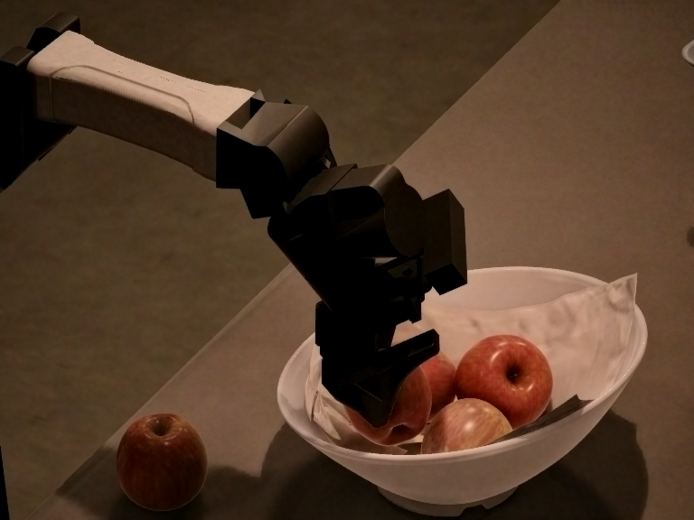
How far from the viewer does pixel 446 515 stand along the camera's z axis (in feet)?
6.882

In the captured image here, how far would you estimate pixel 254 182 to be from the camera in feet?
6.213

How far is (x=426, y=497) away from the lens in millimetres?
2041

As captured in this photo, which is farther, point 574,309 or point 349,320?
point 574,309

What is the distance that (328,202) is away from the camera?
1886 mm

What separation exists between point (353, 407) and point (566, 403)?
0.606 feet

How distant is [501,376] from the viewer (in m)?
2.099

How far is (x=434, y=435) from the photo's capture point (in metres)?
2.062

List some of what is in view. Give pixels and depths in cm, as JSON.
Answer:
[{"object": "white bowl", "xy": [493, 476], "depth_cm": 198.0}]

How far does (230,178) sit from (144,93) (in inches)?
3.87

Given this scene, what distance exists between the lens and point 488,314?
220.0cm

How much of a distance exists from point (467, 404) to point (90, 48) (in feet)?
1.430

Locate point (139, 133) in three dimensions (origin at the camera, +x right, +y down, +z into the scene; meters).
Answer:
(-0.165, -0.101, 1.949)

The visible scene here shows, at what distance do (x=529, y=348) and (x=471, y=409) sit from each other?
0.279 feet

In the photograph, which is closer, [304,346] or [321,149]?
[321,149]

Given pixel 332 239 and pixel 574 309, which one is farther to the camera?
pixel 574 309

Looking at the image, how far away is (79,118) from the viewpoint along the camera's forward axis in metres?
1.972

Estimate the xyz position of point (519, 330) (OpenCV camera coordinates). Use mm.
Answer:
(153, 63, 2186)
